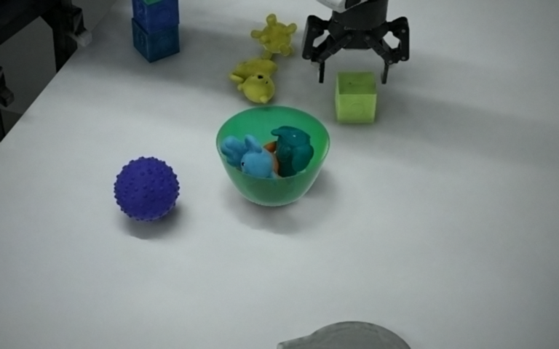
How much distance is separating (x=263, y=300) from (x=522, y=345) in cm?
32.0

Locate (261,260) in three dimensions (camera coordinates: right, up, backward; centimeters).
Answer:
(-2.3, -11.1, -152.1)

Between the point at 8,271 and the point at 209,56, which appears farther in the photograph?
the point at 209,56

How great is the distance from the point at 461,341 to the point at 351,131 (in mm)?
407

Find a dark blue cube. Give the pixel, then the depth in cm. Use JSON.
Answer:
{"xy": [164, 45], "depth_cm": 182.7}

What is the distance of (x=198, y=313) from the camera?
1.453 m

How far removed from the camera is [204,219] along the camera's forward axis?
1576mm

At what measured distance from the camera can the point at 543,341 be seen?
1.427 m

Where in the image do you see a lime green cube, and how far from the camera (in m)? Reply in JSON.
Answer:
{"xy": [356, 103], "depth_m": 1.704}

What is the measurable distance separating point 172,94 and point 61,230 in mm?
317

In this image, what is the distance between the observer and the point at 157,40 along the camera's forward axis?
1814mm

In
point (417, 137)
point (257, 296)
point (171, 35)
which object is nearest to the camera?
point (257, 296)

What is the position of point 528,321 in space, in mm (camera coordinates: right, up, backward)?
(306, -181, -1449)

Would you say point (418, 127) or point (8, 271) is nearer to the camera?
point (8, 271)

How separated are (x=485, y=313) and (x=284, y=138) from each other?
14.01 inches

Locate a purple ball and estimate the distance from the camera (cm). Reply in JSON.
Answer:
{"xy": [150, 188], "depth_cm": 151.5}

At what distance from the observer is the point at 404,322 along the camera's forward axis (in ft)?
4.744

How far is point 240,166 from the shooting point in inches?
60.85

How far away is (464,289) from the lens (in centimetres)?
148.8

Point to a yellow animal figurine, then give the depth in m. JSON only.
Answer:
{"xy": [257, 80], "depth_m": 1.738}

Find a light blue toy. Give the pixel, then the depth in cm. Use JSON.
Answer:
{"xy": [244, 157], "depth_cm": 152.3}

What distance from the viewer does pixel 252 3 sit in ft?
6.419

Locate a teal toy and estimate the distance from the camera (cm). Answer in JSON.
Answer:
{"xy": [289, 155], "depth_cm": 158.6}
